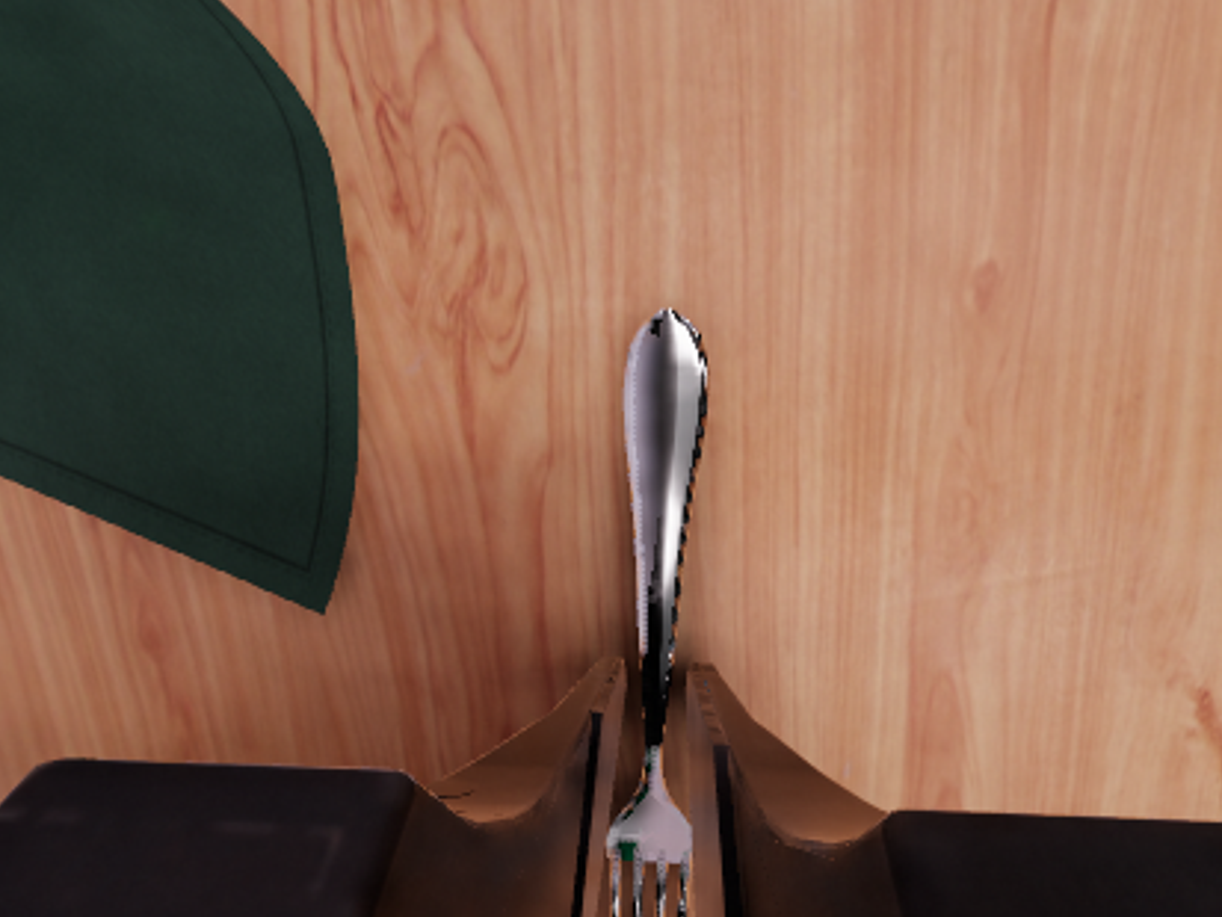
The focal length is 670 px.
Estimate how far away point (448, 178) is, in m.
0.129
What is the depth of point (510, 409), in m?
0.139
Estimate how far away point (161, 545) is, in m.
0.147
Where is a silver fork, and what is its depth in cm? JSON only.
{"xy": [679, 350], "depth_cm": 13.2}
